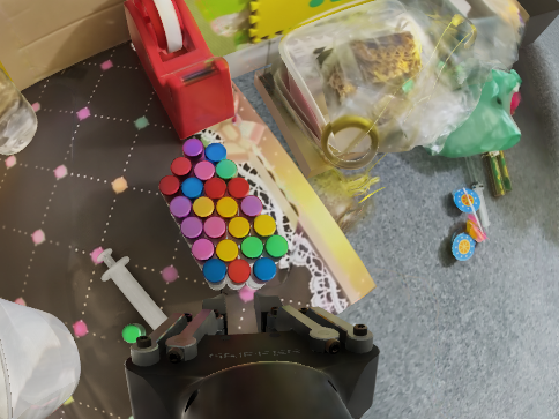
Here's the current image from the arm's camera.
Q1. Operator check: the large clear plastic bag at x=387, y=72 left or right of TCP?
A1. right

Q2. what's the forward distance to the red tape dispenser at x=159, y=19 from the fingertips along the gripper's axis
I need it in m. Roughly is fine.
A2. roughly 0.07m

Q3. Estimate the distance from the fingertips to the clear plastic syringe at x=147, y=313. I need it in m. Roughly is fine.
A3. roughly 0.10m

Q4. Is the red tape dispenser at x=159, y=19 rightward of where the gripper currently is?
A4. nope

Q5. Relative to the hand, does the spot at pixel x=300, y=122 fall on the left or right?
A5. right

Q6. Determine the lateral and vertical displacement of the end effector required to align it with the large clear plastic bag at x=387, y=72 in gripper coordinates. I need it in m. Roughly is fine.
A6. right: 0.19m, up: 0.22m

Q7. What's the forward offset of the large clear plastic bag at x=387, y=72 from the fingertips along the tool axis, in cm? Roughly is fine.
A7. roughly 15cm

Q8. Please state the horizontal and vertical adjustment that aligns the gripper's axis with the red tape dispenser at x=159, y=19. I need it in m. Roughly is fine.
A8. left: 0.07m, up: 0.23m

